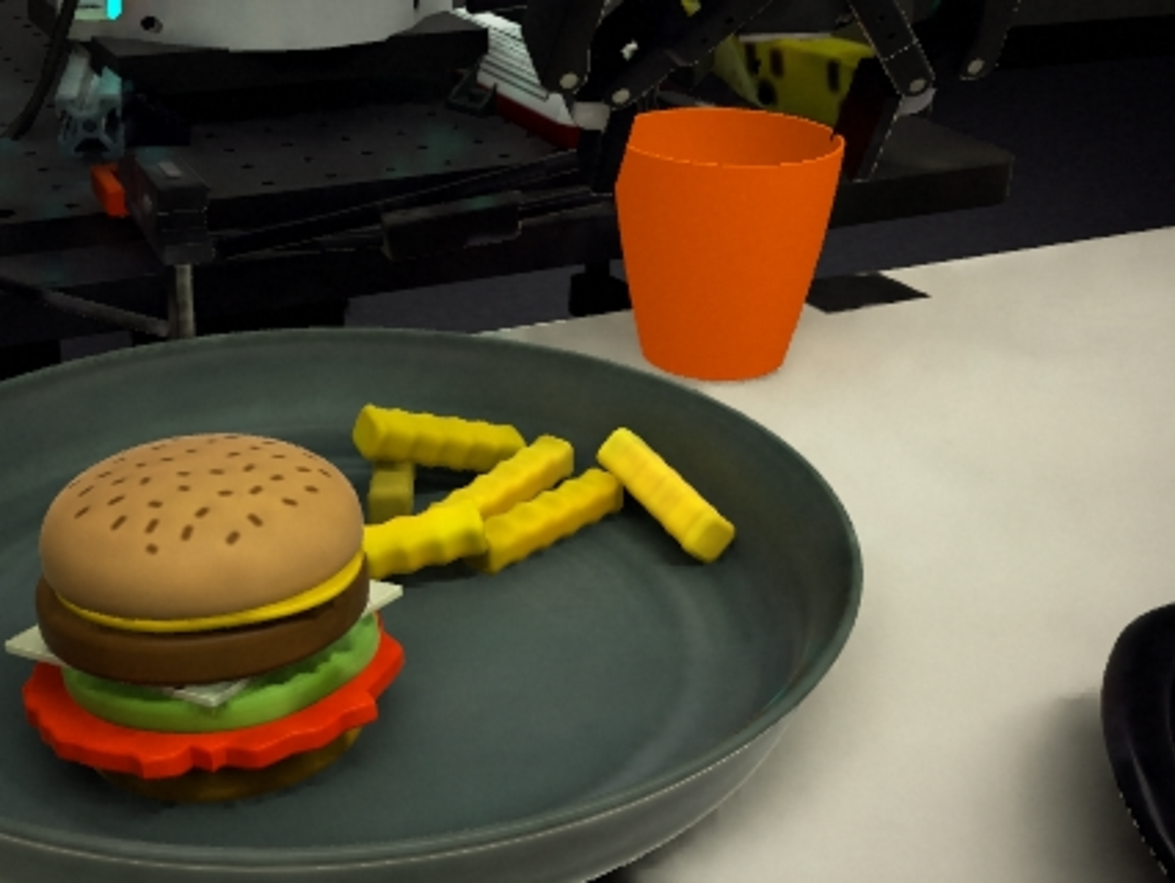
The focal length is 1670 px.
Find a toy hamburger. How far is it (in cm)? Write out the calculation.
Pixel: (172, 544)
Edge pixels: (204, 435), (204, 802)
Size in the image = 802 - 435 = 367 px
True size ≈ 7.6 cm
Depth = focal length · true size / size in the image = 1670 · 7.6 / 367 = 34.6 cm
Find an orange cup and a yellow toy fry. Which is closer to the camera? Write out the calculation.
Orange cup: at (701, 213), depth ≈ 53.6 cm
Yellow toy fry: at (492, 448), depth ≈ 47.3 cm
Compare the depths: 47.3 < 53.6
Closer to the camera: yellow toy fry
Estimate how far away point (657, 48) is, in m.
0.487
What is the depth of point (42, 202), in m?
0.622
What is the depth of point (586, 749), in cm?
36.5
